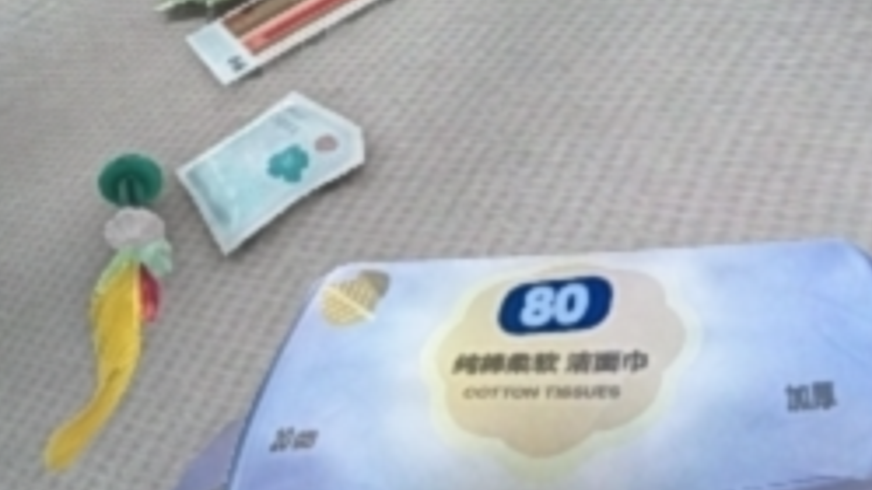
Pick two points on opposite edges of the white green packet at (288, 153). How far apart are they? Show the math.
Physical size ≈ 9.3 cm
Endpoints: (200, 212), (343, 117)
Size in pixels = √((343 - 200)² + (212 - 117)²) = 172 px
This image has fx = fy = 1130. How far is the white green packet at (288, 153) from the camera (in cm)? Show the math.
Distance from the camera = focal length × physical size / size in pixels = 1130 × 9.3 / 172 = 61.1 cm
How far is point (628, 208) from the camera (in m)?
0.500
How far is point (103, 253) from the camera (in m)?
0.597
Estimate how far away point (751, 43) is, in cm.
56.3
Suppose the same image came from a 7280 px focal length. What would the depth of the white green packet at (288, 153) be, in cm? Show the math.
Distance from the camera = focal length × physical size / size in pixels = 7280 × 9.3 / 172 = 393.6 cm
